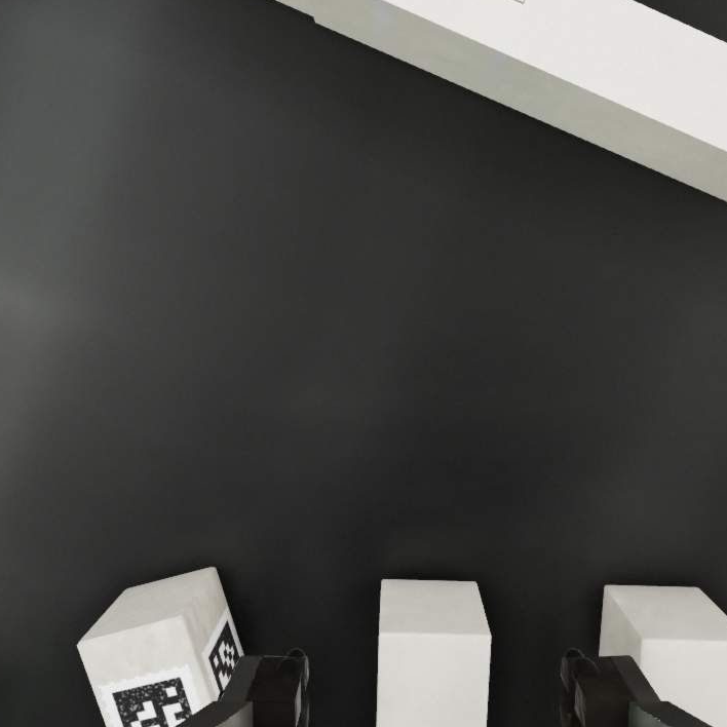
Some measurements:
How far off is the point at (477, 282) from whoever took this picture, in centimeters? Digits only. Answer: 17.7
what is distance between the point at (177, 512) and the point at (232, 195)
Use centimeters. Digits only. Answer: 9.8
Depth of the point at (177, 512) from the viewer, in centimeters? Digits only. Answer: 19.1
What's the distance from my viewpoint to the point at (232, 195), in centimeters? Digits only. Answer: 17.8
